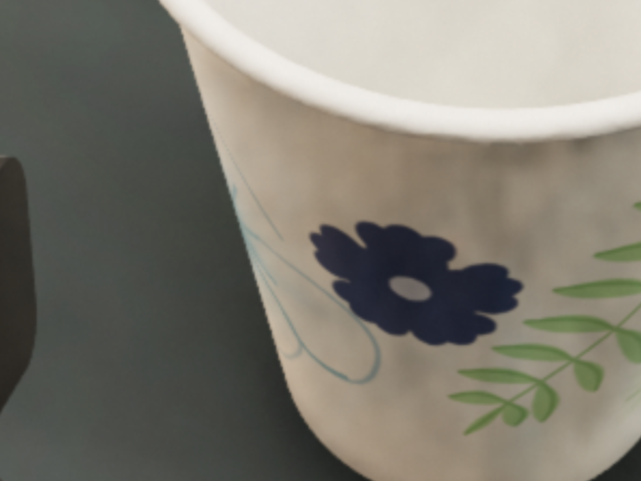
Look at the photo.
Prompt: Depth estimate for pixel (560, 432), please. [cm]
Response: 17.8

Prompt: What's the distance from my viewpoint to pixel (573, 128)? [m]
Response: 0.124

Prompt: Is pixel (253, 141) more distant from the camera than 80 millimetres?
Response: yes

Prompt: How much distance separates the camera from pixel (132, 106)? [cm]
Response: 23.9

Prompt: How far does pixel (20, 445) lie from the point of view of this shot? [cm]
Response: 20.3

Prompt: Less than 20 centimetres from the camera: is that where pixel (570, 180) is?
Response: yes

